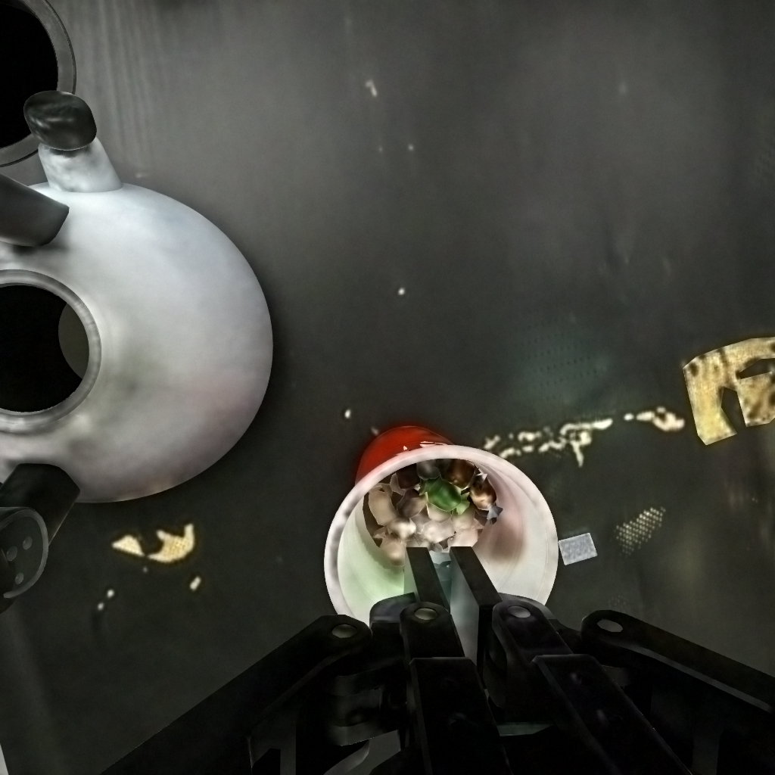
* **gripper line-up move for the dark brown sweet at x=410, y=475 (centimetres; count left and down as positive):** +0, -2
* **gripper advance to level with the green sweet at x=446, y=492 (centimetres):** 4
* **the brown sweet at x=463, y=475 z distance from camera (centimetres):** 20
* **the green sweet at x=446, y=492 L-R distance from jaws (centimetres; count left as positive):** -1
* **Up/down (gripper camera) from the gripper's centerline to the green sweet at x=446, y=492:** up
* **jaw alignment to the brown sweet at x=463, y=475 (centimetres; use signs: + is left and down):** -2, -2
* **gripper advance to level with the dark brown sweet at x=410, y=475 (centimetres):** 4
